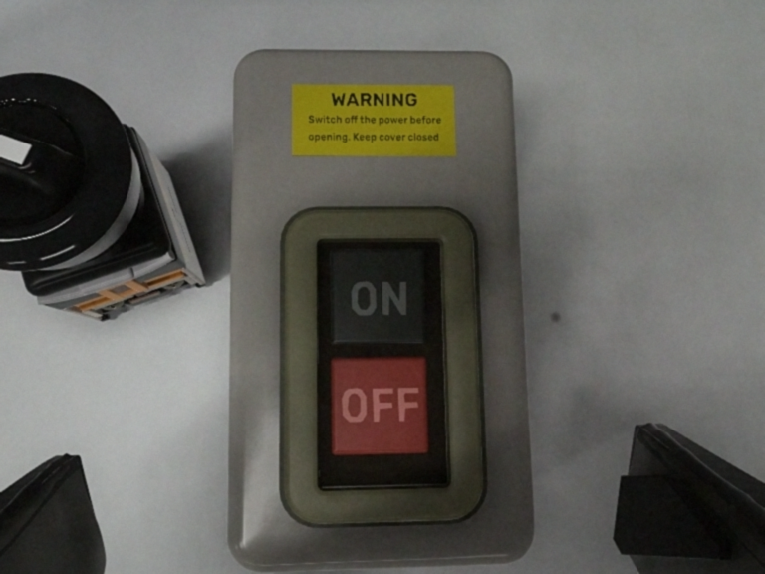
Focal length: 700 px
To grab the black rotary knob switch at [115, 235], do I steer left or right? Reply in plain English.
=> For the black rotary knob switch at [115, 235], it's left.
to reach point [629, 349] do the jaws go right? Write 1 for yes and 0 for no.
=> 1
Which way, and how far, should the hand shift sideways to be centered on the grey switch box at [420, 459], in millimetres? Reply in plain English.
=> Just about 9 mm right.
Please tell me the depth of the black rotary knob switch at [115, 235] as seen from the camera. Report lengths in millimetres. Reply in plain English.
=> 120 mm.
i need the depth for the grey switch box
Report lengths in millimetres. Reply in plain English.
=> The camera is 118 mm from the grey switch box.
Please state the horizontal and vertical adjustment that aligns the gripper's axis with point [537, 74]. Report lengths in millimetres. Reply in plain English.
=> Shift 49 mm right and 58 mm up.
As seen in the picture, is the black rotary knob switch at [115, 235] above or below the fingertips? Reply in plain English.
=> In the picture, the black rotary knob switch at [115, 235] is above the fingertips.
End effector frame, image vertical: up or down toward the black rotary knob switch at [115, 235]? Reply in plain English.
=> Move the hand up.
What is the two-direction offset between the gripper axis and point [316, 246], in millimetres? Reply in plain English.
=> Slide 8 mm left and 33 mm up.
